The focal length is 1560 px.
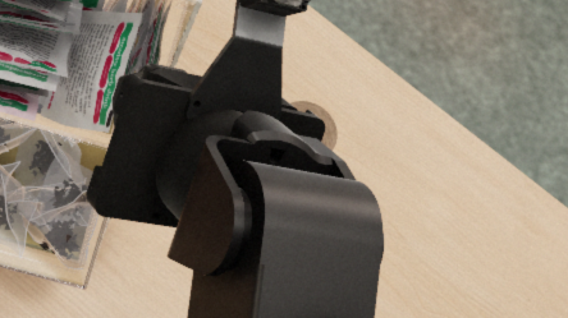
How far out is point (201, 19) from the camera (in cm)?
113.8

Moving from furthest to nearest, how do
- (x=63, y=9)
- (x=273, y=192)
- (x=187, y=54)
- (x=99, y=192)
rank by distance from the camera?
1. (x=187, y=54)
2. (x=63, y=9)
3. (x=99, y=192)
4. (x=273, y=192)

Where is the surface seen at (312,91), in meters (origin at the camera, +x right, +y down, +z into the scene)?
(0.021, -0.050, 1.142)

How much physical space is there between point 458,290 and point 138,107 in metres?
0.474

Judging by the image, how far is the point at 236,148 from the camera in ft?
2.175

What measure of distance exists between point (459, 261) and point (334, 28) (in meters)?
0.199

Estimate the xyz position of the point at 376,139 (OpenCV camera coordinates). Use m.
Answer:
(0.068, -0.014, 1.141)

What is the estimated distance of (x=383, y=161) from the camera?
1135 mm

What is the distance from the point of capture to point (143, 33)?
0.893 m

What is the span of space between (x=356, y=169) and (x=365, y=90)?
0.066 metres

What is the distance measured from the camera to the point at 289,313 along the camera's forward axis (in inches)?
24.39

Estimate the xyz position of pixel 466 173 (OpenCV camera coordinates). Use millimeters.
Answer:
(135, 10, 1153)

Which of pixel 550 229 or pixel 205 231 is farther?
pixel 550 229

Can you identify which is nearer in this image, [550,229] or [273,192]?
[273,192]

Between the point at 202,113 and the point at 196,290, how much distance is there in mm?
90

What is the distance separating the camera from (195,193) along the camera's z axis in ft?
2.136

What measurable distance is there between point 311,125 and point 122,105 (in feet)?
0.310

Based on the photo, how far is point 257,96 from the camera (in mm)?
713

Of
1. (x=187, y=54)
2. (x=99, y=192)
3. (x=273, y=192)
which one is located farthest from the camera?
(x=187, y=54)

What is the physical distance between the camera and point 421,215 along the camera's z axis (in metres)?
1.127

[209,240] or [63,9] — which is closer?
[209,240]

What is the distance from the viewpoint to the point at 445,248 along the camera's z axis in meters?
1.122

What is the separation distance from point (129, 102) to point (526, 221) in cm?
52.9
